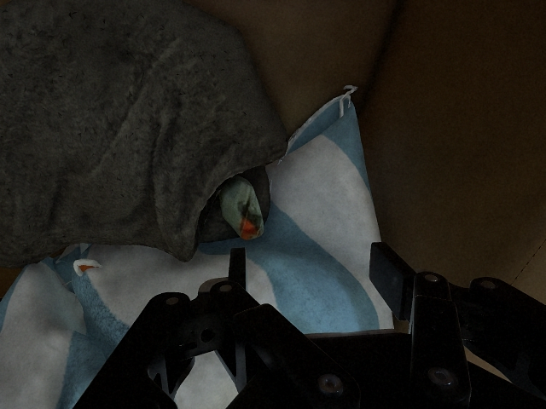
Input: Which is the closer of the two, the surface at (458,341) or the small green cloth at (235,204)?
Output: The closer one is the surface at (458,341).
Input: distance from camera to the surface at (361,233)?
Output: It's about 28.2 cm away.
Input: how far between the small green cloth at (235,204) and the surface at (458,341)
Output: Looks like 23.9 cm.
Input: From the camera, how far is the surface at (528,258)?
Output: Around 18.0 cm.
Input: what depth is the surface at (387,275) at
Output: About 14.8 cm from the camera.
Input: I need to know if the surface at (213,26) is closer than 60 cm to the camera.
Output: Yes
